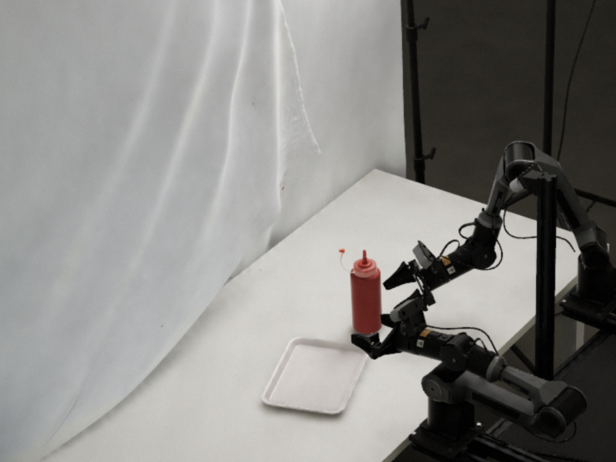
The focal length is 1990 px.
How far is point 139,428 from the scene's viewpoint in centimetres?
430.9

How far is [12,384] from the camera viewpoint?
4.14m

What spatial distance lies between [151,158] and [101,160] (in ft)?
0.51

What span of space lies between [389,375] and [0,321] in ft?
2.94

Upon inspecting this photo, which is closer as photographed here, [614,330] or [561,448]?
[561,448]

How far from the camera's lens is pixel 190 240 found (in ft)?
14.55

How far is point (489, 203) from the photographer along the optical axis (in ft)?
14.64

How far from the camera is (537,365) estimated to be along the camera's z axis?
4.37 metres

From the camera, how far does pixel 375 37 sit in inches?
195.43

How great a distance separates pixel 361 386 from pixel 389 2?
1066 mm

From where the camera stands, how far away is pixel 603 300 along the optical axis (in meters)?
4.54

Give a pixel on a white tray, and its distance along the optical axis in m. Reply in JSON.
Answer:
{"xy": [309, 372], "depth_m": 4.444}

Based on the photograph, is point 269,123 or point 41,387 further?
point 269,123

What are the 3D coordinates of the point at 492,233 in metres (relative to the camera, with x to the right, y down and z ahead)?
(0.416, 0.006, 4.487)

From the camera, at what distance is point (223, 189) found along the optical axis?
448.9 centimetres

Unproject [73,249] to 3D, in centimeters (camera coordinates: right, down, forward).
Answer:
(-49.3, 3.9, 417.3)

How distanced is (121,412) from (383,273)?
778 millimetres

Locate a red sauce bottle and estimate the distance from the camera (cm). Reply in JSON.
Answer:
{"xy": [370, 315], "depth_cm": 453.0}

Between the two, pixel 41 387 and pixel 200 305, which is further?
pixel 200 305
